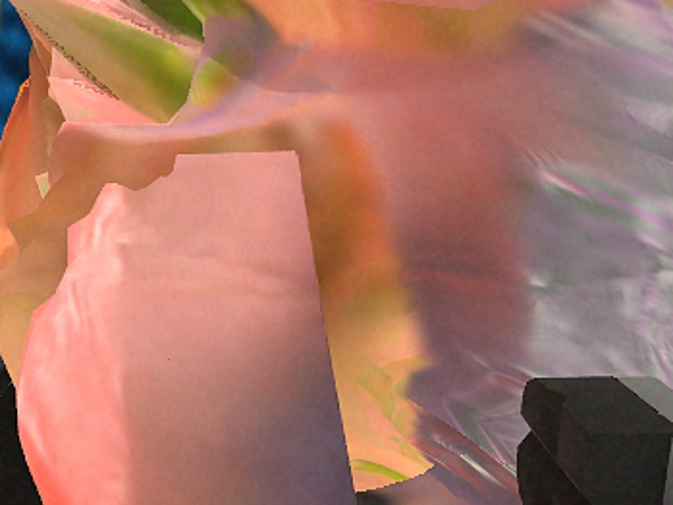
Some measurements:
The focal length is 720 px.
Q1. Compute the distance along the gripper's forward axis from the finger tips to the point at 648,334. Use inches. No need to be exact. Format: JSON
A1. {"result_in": 2}

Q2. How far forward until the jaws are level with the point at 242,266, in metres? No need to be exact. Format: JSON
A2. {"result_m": 0.05}

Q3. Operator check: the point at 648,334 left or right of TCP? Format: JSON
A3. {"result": "right"}

